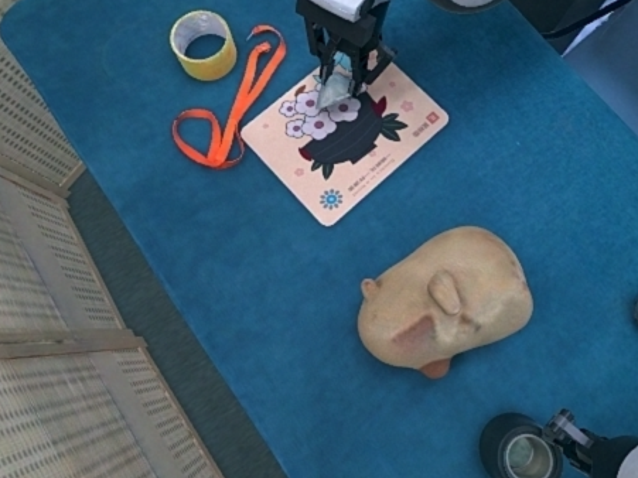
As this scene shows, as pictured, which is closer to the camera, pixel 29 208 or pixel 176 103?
pixel 176 103

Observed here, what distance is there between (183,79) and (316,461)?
1.981 feet

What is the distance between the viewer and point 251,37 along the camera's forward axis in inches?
29.54

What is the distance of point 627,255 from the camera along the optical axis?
0.652 m

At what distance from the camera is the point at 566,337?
63.3 centimetres

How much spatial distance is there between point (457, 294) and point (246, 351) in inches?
11.95

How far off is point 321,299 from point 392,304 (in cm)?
13.5

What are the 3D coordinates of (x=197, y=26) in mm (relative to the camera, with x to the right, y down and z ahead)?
(-192, -340, 731)

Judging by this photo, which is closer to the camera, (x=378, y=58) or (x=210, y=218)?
(x=378, y=58)

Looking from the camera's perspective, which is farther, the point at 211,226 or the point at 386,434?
the point at 211,226

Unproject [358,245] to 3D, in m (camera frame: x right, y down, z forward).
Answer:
(0.060, 0.009, 0.672)

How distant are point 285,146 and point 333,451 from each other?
1.448 ft

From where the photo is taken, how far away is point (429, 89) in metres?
0.719

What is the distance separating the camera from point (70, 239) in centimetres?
135.8

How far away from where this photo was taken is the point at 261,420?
0.630 m

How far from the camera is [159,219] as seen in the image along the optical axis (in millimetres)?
693

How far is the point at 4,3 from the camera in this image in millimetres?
966
